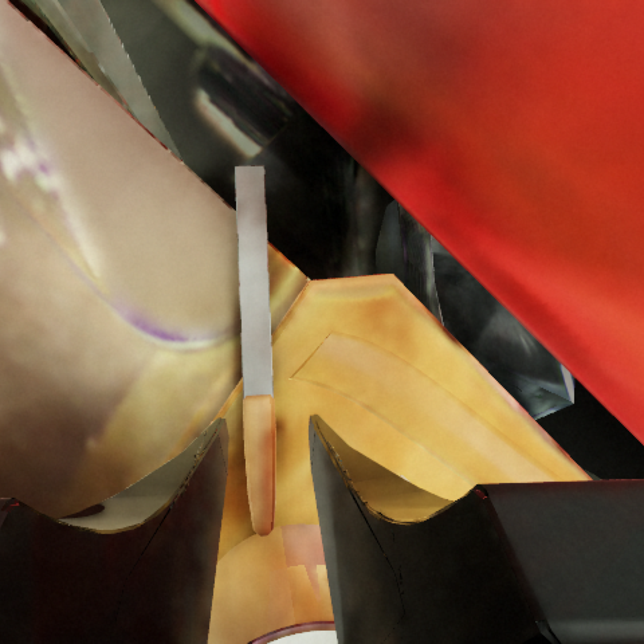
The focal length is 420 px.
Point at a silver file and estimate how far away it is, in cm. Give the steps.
Pixel: (264, 404)
Edges: (248, 166), (264, 536)
Span in the image = √((264 − 248)² + (536 − 166)²) = 370 px
Physical span ≈ 14.1 cm
Depth = focal length × physical span ÷ span in the image = 420 × 14.1 ÷ 370 = 16.0 cm
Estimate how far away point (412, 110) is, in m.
0.12
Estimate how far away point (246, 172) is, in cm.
16.3
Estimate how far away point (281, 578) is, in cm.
14.6
